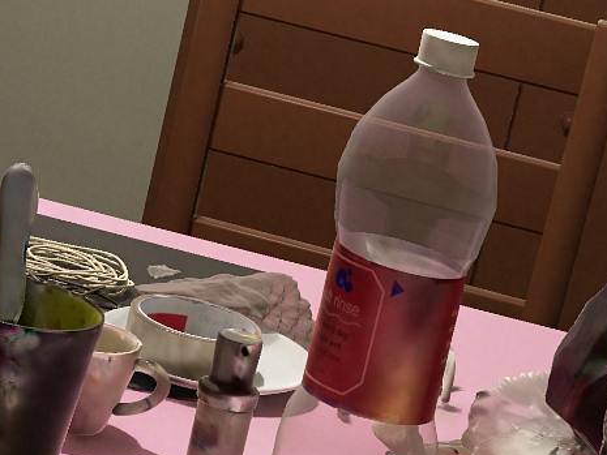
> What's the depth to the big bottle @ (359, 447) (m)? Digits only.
1.37
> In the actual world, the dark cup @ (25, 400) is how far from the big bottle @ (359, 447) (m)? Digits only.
0.21
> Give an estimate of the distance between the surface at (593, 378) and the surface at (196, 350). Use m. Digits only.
0.25
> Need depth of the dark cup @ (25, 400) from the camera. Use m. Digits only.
1.25
